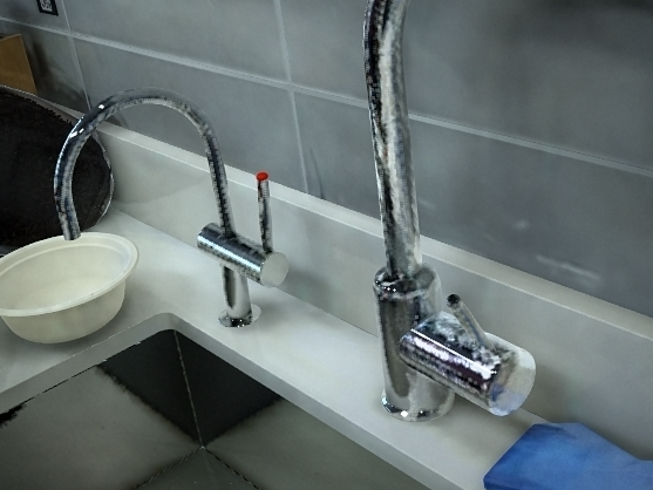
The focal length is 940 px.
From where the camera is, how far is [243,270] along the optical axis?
31.10 inches

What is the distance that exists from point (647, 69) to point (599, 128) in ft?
0.166

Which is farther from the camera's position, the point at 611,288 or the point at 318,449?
the point at 318,449

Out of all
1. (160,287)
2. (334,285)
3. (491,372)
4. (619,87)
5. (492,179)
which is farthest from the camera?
(160,287)

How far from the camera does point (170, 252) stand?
992mm

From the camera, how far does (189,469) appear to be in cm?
93.8

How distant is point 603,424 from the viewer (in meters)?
0.633

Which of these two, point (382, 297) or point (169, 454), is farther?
point (169, 454)

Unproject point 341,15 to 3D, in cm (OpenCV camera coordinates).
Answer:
(1.1, -17.0, 70.1)

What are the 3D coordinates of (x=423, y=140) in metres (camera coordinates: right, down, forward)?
(0.071, -0.076, 0.687)

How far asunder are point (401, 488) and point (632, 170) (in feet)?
0.952

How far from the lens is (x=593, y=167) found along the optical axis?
1.904 feet

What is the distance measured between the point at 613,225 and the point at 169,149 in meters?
0.524

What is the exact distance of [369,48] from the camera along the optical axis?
1.905 ft

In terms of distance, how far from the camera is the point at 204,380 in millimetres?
895

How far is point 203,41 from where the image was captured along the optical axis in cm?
86.0

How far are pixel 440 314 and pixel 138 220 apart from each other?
1.690 ft
